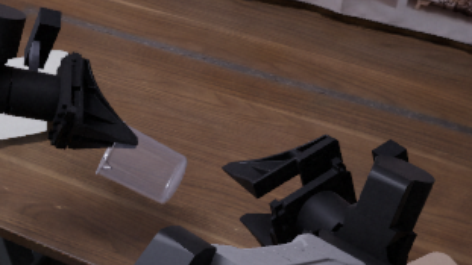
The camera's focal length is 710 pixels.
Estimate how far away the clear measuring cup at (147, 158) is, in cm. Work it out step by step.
Real size ≈ 6.7 cm
Opposite edges: (132, 189), (156, 141)
Apparent size = √((156 - 132)² + (189 - 141)²) = 54 px
Distance from the camera = focal length × real size / apparent size = 710 × 6.7 / 54 = 88.1 cm
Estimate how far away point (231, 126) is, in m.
1.140
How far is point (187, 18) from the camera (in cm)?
136.5
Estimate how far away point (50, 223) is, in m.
0.987
